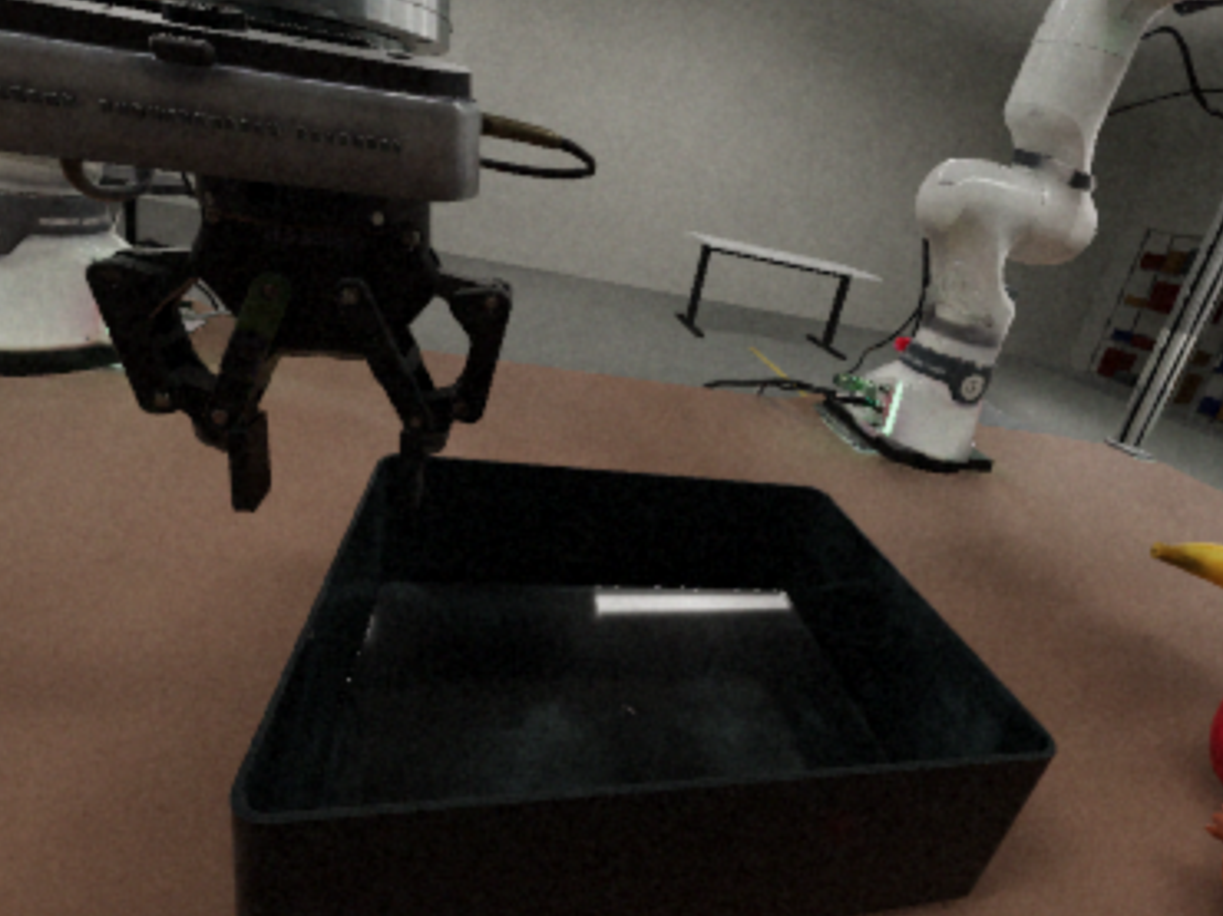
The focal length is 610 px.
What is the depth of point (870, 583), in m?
0.41
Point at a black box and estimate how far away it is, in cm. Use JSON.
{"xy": [434, 818], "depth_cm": 19.0}
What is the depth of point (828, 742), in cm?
36.5
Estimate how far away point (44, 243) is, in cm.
55.0
